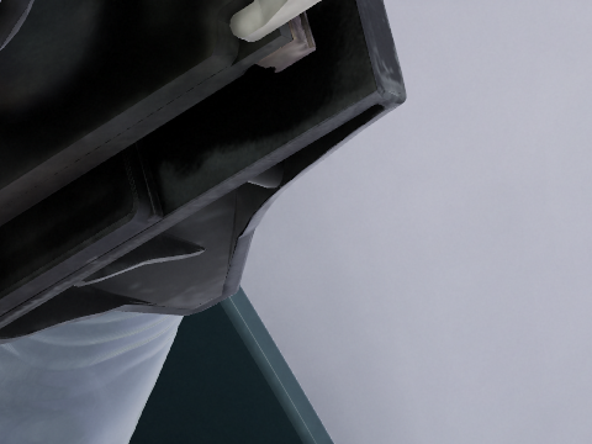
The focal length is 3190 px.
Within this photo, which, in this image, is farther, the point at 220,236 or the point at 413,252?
the point at 413,252

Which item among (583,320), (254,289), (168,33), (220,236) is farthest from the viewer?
(254,289)

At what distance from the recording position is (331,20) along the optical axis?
1.814 feet

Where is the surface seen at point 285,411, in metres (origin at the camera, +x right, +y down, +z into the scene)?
(-0.003, 0.054, 0.910)

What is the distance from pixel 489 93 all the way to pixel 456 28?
2.4cm

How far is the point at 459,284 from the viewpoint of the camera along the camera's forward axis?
0.947 metres

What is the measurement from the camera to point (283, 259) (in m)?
0.991

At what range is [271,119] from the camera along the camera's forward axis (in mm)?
556

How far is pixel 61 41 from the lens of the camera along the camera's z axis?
541 mm

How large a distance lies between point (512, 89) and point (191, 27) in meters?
0.408

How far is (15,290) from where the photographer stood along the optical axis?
1.888 feet

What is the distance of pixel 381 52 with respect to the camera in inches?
21.67

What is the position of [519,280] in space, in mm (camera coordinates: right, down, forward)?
(65, 17, 933)

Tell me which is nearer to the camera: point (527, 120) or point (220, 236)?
point (220, 236)

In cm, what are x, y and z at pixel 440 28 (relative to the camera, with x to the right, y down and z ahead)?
(4.4, -5.8, 96.0)

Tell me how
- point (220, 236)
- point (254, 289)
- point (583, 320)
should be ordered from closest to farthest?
point (220, 236), point (583, 320), point (254, 289)

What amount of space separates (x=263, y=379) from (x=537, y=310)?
84mm

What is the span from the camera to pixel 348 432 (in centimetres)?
96.8

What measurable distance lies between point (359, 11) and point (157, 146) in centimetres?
4.7

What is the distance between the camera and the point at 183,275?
632 millimetres

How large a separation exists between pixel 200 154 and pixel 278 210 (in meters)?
0.430

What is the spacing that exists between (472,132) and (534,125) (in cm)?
2.2

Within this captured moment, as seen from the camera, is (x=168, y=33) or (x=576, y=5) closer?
(x=168, y=33)
